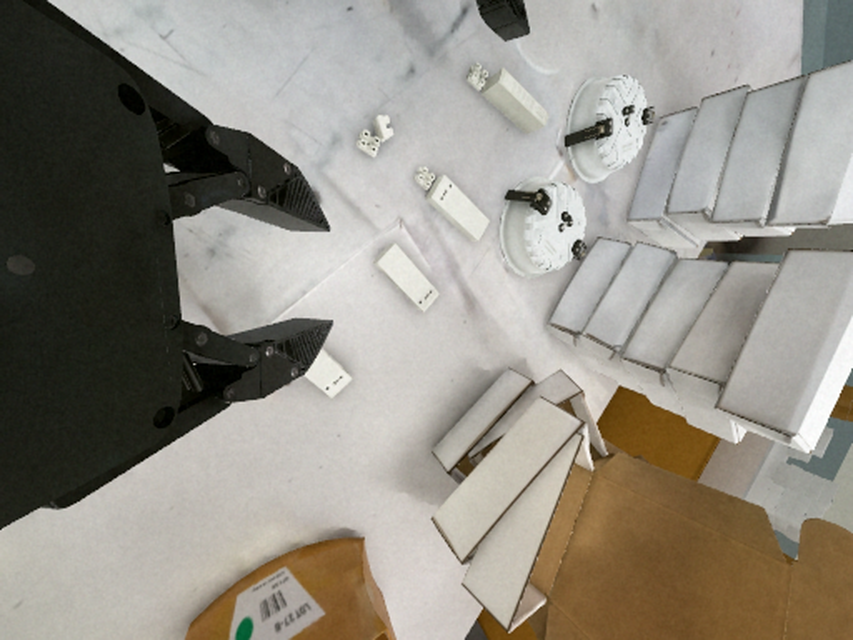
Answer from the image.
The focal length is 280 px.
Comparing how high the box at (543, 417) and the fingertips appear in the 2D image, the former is lower.
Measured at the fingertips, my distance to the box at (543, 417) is 312 mm.
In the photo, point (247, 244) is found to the left of the gripper.
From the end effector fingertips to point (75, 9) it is 278 mm.
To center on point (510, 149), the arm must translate right.
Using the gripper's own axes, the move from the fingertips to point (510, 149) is 177 mm to the right, 193 mm up and 277 mm forward.
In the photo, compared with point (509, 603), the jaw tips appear higher.
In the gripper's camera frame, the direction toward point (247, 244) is up.
